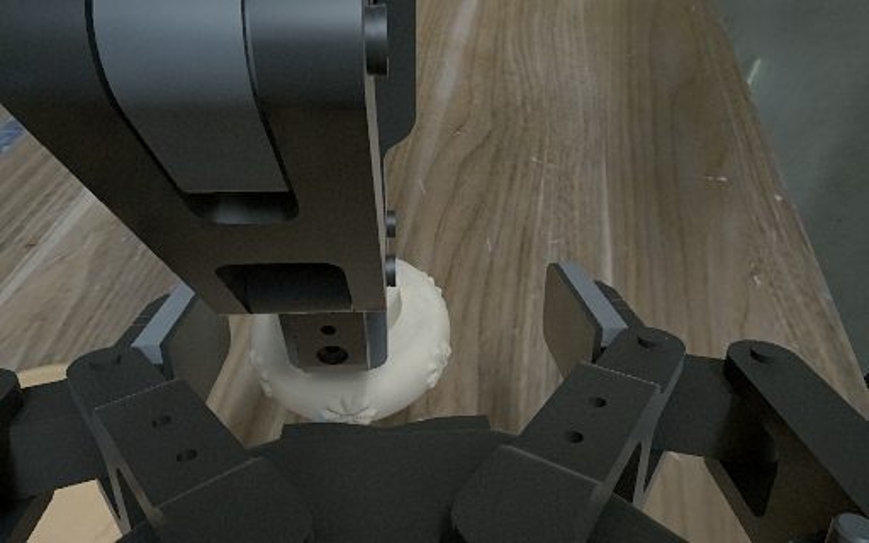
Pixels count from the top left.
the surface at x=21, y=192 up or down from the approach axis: down
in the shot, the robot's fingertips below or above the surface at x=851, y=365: above
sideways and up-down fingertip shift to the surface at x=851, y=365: 8.0 inches right, then 3.1 inches down
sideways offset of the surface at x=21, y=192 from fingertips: 8.0 inches left
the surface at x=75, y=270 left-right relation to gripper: left
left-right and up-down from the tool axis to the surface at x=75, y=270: 6.1 inches left, then 1.9 inches down
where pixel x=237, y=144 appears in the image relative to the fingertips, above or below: above
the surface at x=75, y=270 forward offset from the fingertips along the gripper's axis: 5.6 inches
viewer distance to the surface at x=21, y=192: 13.1 inches
